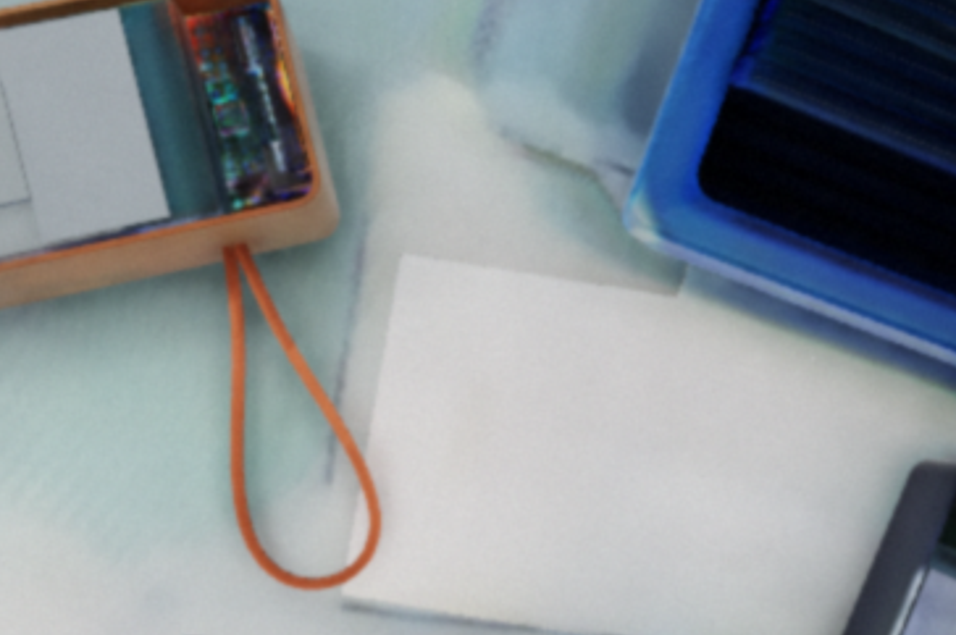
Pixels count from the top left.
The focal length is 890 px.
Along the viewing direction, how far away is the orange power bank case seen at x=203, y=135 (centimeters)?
24.3 centimeters

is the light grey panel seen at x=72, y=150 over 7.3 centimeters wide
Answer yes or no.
No

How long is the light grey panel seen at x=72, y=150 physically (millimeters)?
57 millimeters

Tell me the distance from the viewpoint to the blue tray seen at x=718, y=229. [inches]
9.2 inches

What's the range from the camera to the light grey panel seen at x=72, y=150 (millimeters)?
237 millimeters

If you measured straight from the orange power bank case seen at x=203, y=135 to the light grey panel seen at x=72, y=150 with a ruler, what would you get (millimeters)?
34 millimeters

